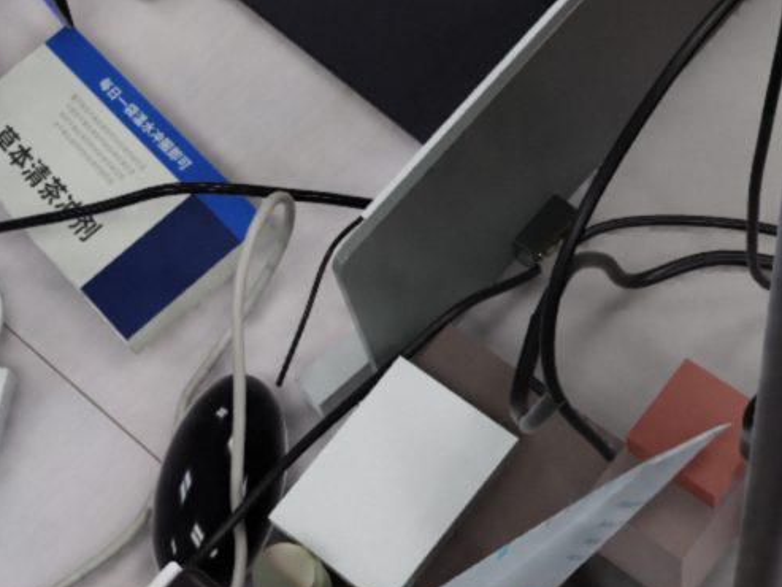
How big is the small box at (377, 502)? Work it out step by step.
Actual size ≈ 9.9 cm
Opposite edges: (327, 567), (460, 398)
Size in the image = √((460 − 327)² + (567 − 398)²) = 215 px
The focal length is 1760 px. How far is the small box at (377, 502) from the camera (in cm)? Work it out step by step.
Distance from the camera = focal length × actual size / size in the image = 1760 × 9.9 / 215 = 81.0 cm
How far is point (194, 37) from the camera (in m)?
1.02
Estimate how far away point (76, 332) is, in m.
0.94
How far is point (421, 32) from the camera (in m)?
0.98
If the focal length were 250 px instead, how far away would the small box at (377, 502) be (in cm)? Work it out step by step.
Distance from the camera = focal length × actual size / size in the image = 250 × 9.9 / 215 = 11.5 cm
